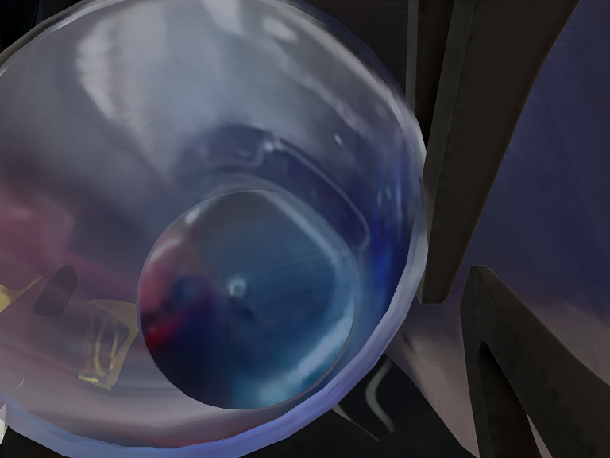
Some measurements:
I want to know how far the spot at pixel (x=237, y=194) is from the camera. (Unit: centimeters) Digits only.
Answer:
15.1
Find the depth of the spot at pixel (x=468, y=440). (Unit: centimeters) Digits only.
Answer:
20.9
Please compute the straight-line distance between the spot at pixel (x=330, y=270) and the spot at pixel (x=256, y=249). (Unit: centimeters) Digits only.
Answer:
1.9
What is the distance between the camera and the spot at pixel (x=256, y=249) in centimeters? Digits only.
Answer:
14.6
